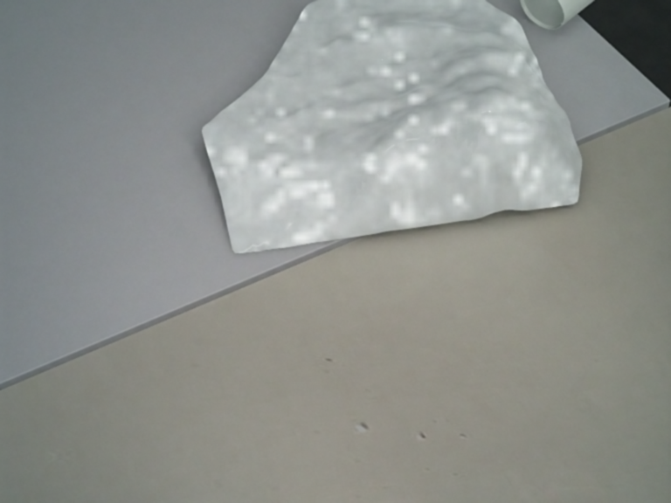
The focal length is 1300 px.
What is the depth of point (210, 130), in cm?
115.0
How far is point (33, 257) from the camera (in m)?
1.094
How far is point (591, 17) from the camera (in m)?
2.446
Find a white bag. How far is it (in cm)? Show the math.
Location: (371, 126)
Endpoints: (203, 138), (547, 87)
Apparent size = sqrt((547 - 203)**2 + (138 - 87)**2) = 348 px
True size ~ 30.6 cm
Distance from the camera = focal length * true size / apparent size = 1300 * 30.6 / 348 = 114.3 cm
